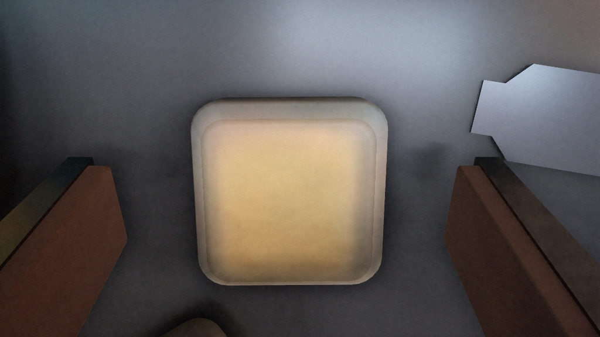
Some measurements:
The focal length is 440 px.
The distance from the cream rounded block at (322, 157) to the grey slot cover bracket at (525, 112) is 4.1 centimetres.
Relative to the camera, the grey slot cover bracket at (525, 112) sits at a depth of 8.3 centimetres.
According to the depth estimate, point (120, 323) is 9.6 centimetres from the camera.
